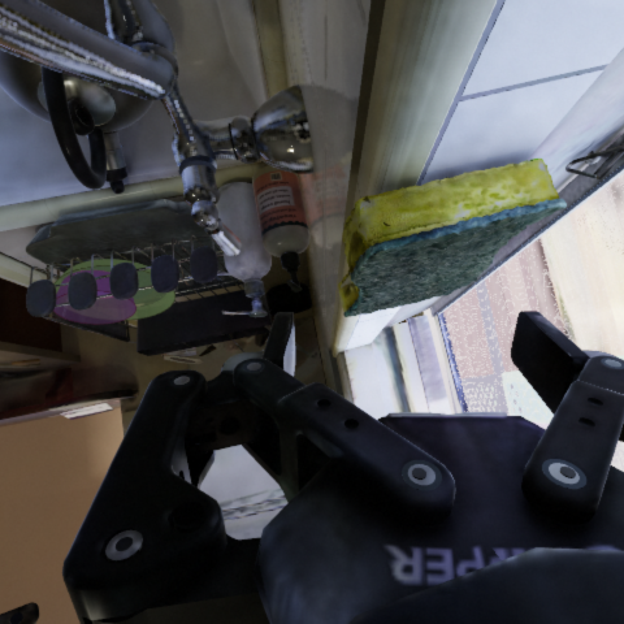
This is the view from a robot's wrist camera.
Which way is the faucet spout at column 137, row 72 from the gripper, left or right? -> left
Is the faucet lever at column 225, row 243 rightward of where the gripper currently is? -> nope
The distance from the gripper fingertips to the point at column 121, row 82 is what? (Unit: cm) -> 17.8 cm
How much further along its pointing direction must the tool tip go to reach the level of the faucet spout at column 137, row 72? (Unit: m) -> 0.078 m
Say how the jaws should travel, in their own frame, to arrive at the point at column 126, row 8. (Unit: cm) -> left: 12.9 cm / up: 12.8 cm / forward: 9.3 cm
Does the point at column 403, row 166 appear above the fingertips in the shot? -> yep
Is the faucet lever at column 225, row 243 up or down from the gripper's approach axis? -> down
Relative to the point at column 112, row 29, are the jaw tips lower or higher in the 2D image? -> lower
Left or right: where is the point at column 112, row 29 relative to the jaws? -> left
